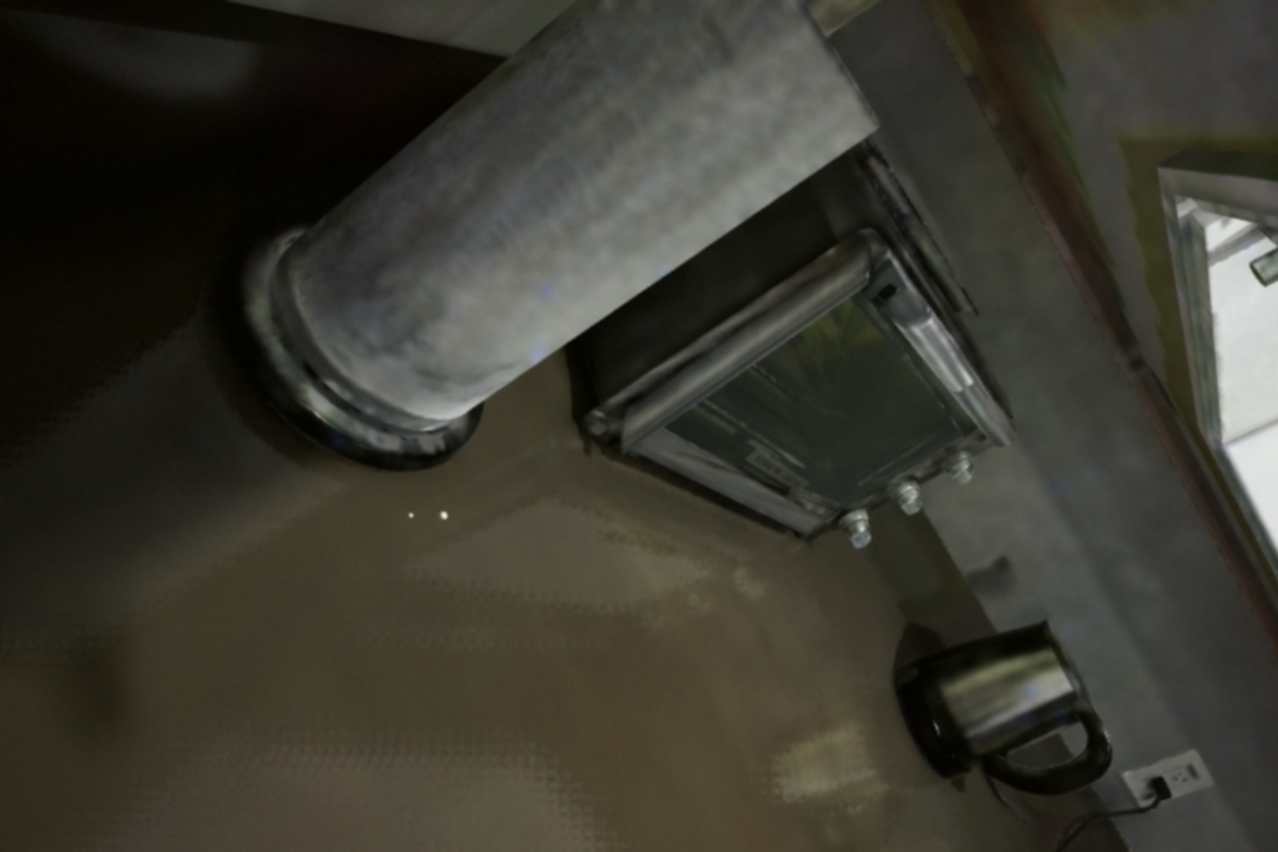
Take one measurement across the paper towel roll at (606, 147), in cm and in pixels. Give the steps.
Physical size ≈ 29.0 cm
Opposite edges: (303, 356), (808, 9)
Size in pixels = √((808 − 303)² + (356 − 9)²) = 613 px
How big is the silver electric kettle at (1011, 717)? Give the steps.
Physical size ≈ 17.2 cm
Opposite edges: (949, 747), (1084, 683)
Size in pixels = √((1084 − 949)² + (747 − 683)²) = 149 px
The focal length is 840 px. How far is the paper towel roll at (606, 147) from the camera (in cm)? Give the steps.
Depth = focal length × physical size / size in pixels = 840 × 29.0 / 613 = 39.7 cm
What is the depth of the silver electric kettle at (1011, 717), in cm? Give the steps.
Depth = focal length × physical size / size in pixels = 840 × 17.2 / 149 = 97.0 cm
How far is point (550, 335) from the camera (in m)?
0.432
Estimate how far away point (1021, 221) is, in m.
1.066
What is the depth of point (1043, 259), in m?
1.076
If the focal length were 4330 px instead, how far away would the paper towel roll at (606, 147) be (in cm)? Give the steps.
Depth = focal length × physical size / size in pixels = 4330 × 29.0 / 613 = 204.8 cm
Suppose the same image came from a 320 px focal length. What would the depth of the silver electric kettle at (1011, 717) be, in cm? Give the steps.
Depth = focal length × physical size / size in pixels = 320 × 17.2 / 149 = 36.9 cm
